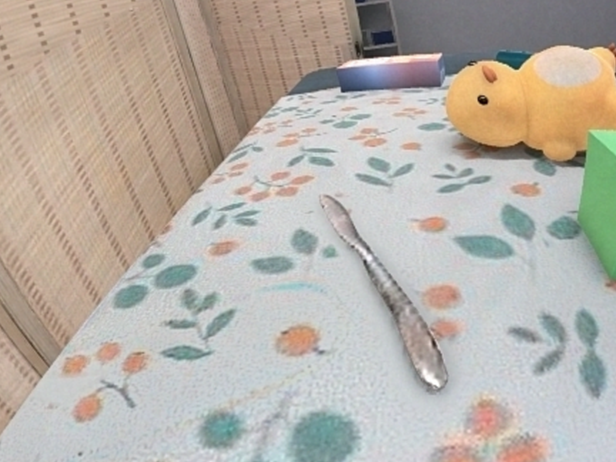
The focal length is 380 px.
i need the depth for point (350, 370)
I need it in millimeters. I'd estimate 182 millimeters.
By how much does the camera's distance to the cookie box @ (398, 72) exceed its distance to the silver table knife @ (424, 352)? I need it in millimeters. The cookie box @ (398, 72) is farther by 478 millimeters.
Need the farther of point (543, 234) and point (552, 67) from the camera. Point (552, 67) is the more distant one.
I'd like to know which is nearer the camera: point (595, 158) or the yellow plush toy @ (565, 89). point (595, 158)
